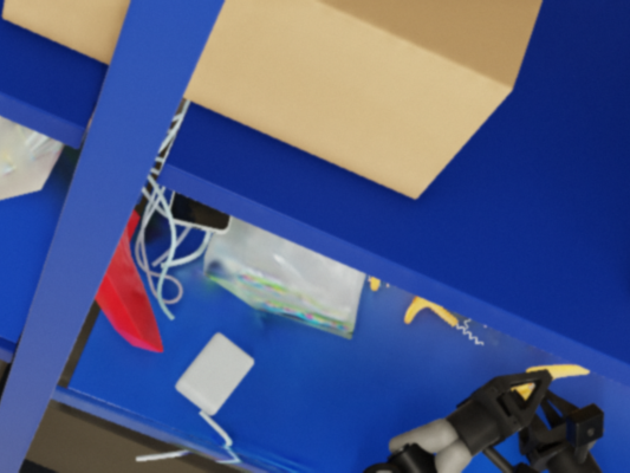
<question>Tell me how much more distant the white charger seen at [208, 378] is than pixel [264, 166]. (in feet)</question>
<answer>2.0 ft.</answer>
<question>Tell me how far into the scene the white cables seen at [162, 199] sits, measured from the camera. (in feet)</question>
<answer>6.6 ft.</answer>
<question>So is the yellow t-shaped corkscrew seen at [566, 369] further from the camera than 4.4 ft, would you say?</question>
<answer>Yes.</answer>
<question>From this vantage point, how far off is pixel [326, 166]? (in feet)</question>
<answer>4.6 ft.</answer>
